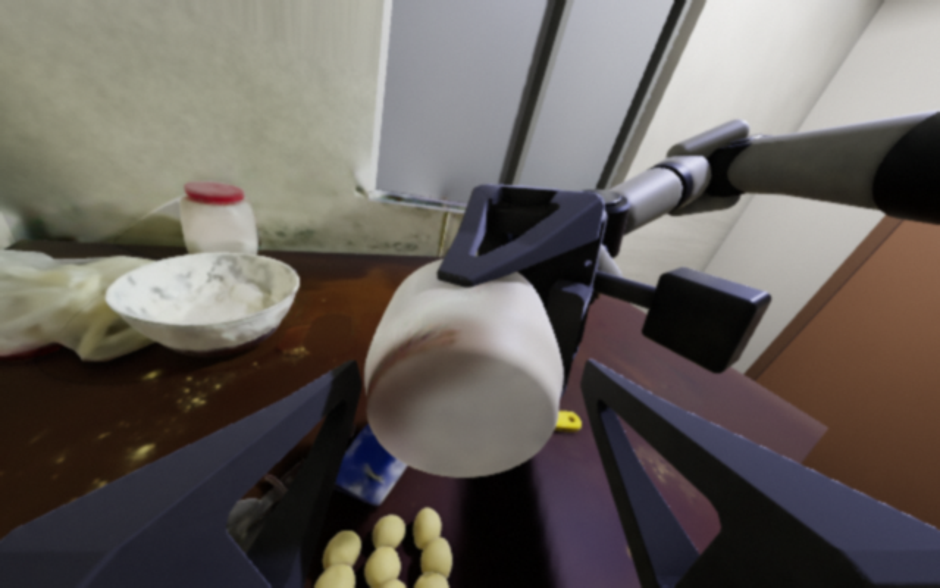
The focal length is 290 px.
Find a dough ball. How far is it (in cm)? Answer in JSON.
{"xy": [392, 525], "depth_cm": 28.6}
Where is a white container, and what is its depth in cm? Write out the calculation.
Pixel: (498, 409)
Edge pixels: (367, 354), (562, 388)
Apparent span = √((562 - 367)² + (388 - 354)²) = 198 px
Real span ≈ 6.5 cm
Distance from the camera = focal length · real span / apparent span = 290 · 6.5 / 198 = 9.5 cm
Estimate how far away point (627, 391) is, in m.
0.084
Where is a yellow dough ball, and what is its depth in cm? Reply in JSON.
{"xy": [350, 540], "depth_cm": 26.8}
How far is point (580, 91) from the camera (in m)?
1.065
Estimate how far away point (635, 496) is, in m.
0.086
